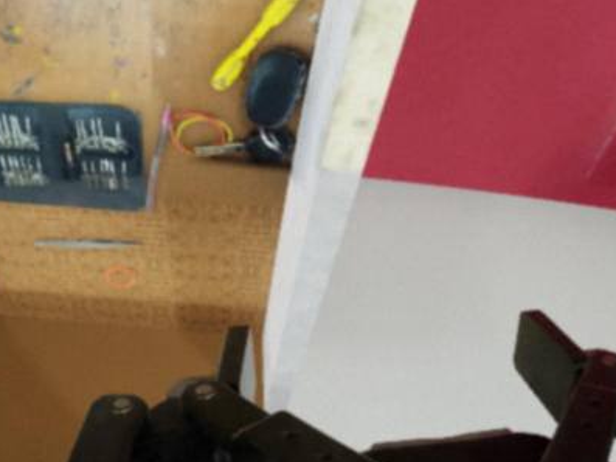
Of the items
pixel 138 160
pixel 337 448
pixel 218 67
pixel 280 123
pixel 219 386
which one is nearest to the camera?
pixel 337 448

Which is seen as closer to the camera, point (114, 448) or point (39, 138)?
point (114, 448)

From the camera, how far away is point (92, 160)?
36.9 cm

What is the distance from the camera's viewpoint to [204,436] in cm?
10.1

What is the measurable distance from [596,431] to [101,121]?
0.36 metres

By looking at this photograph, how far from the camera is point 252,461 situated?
8.3 centimetres

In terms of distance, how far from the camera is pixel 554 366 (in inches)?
4.91

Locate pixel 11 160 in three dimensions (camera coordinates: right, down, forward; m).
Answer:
(-0.248, -0.060, 0.360)

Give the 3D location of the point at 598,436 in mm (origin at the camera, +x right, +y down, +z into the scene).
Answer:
(52, 37, 73)

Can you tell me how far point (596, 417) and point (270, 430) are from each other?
0.203 feet

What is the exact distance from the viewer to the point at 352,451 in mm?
77

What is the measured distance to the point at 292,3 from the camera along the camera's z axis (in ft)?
0.92

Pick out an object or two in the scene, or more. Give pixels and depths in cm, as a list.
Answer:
- black oval case (289, 75): 31.5 cm
- yellow handled screwdriver (280, 8): 28.1 cm
- metal prying tweezers (51, 242): 44.2 cm
- thin pinkish rod (159, 146): 36.5 cm

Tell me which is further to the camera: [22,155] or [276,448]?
[22,155]

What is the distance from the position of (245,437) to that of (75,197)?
14.83 inches

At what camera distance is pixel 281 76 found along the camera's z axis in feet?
1.04

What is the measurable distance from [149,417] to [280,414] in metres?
0.03

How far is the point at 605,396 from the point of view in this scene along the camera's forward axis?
0.09 meters
